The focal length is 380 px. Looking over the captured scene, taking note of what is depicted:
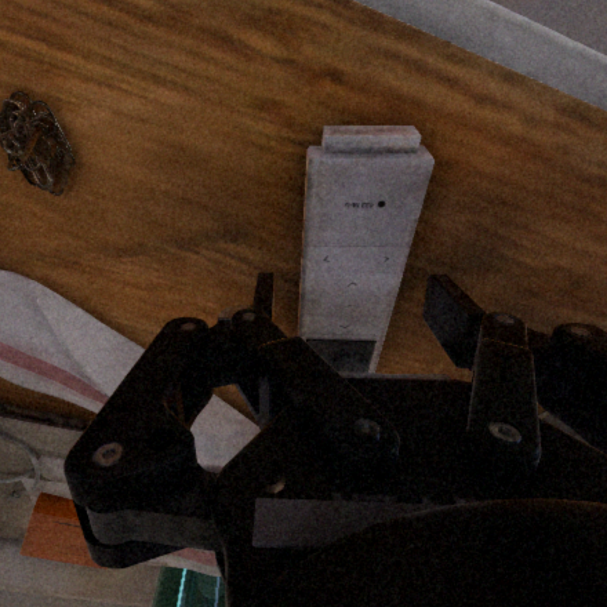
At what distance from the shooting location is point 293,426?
84 mm

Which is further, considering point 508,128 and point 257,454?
point 508,128

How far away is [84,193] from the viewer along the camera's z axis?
14.5cm

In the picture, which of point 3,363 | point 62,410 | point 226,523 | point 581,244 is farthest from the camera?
point 62,410

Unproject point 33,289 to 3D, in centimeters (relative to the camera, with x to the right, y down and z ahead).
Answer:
(-13.8, -0.8, 17.8)

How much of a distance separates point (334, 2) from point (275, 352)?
10.4 cm

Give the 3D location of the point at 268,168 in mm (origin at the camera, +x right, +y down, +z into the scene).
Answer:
(-15, -53, 142)

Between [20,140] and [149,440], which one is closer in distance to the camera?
[149,440]

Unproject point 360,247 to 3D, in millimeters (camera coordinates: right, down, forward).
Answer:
(22, -23, 154)

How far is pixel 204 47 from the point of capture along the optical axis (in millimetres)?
112

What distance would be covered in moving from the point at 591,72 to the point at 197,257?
0.532 feet

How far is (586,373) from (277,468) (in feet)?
0.330

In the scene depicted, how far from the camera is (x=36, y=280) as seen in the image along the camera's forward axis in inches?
6.98

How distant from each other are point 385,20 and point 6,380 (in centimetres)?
29.1

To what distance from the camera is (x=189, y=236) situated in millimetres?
163

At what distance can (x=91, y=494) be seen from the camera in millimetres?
69

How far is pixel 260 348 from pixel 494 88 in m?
0.115

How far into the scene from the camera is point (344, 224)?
0.145 meters

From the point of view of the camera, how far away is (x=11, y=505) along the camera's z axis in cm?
35.8

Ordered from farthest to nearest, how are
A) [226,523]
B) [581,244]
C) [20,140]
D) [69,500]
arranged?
[69,500] > [581,244] > [20,140] > [226,523]

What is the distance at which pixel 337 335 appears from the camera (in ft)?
0.631

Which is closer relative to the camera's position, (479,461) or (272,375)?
(479,461)

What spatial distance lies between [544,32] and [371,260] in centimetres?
9.2
